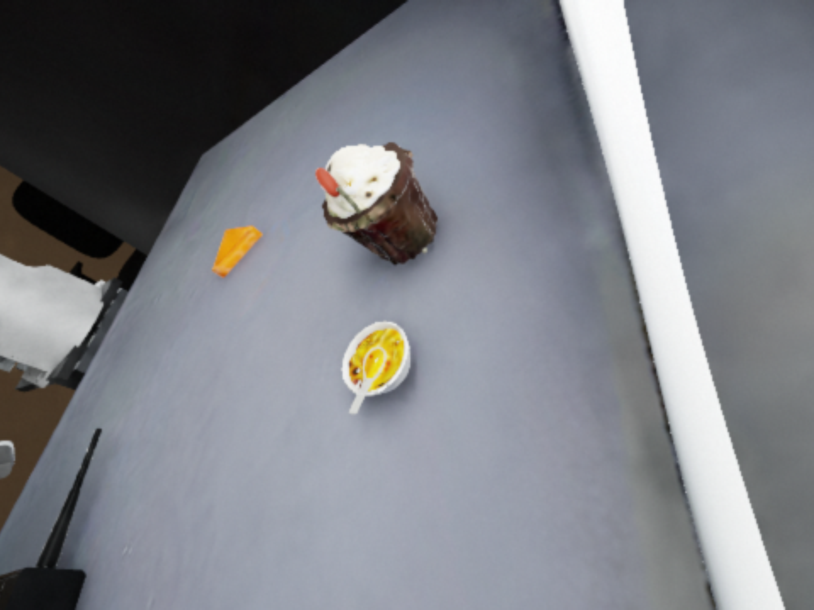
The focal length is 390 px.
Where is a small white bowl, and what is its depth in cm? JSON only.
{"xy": [362, 363], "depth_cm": 20.1}
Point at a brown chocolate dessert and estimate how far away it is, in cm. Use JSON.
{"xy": [355, 204], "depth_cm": 19.7}
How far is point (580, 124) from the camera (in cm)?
21.4
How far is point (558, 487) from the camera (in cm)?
13.6
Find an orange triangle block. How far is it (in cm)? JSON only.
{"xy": [245, 239], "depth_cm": 38.9}
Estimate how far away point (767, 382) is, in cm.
11.8
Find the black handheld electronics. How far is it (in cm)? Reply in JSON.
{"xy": [27, 590], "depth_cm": 25.3}
